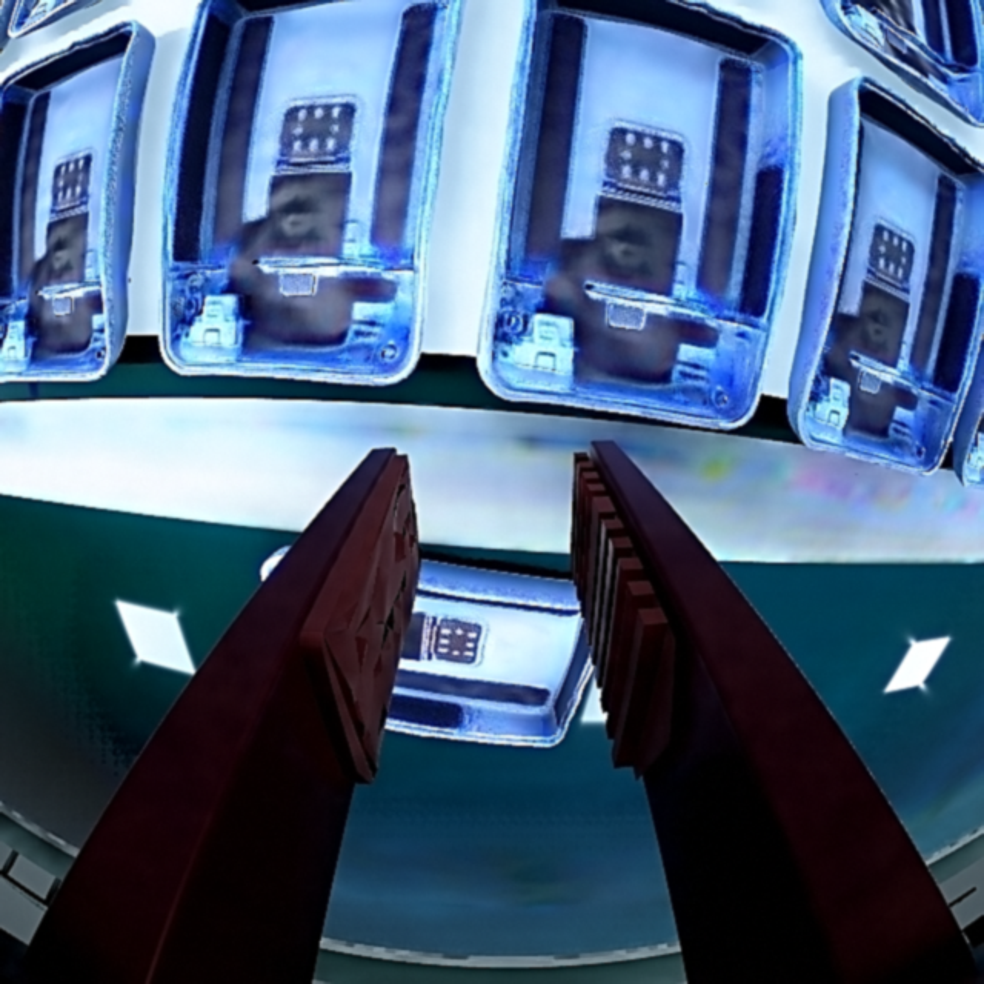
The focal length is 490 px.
[request] From the tips of the fingers, how far forward along the approach axis is the point at (383, 890)?
A. 5.3 centimeters B. 51.9 centimeters C. 11.3 centimeters D. 24.2 centimeters
[reply] A
[request] What depth does the camera see the point at (448, 608) at?
A. 7.8 centimeters B. 53.5 centimeters C. 28.2 centimeters D. 14.9 centimeters
[reply] D
[request] Does the hand's line of travel pass the point at (272, 274) at a distance of 3.2 centimeters or less?
A. Yes B. No
[reply] B
[request] Test item: indicate whether the point at (383, 890) is located left or right of the gripper.
A. left B. right
[reply] A
[request] What left-right and up-down translation of the end effector aligns it with the point at (448, 608), leaving depth alone?
A. left: 1.4 centimeters, then up: 5.8 centimeters B. left: 1.4 centimeters, then down: 5.8 centimeters
[reply] B
[request] In the wrist cam view, is the point at (383, 890) up or down from where the gripper points, and by how much?
A. up: 32.7 centimeters B. down: 32.7 centimeters
[reply] B
[request] How far must you still advance to be level with the point at (272, 274)?
A. 33.8 centimeters B. 8.4 centimeters C. 4.1 centimeters D. 16.8 centimeters
[reply] C
